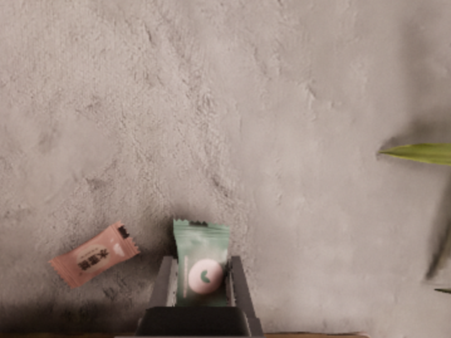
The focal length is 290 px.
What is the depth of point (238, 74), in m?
0.153
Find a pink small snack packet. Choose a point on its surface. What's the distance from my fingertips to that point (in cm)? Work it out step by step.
Where the fingertips would meet: pixel (202, 270), depth ≈ 14.4 cm
Pink small snack packet: pixel (117, 245), depth ≈ 16.8 cm
Ahead = object depth − fingertip depth = 16.8 − 14.4 = 2.4 cm
Right of the fingertips ≈ -5.0 cm
Down from the fingertips ≈ -0.6 cm
Total distance = √(ahead² + right² + down²) = √(2.4² + (-5.0)² + (-0.6)²) = 5.6 cm
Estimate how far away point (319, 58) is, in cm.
15.1
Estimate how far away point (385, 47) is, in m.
0.150
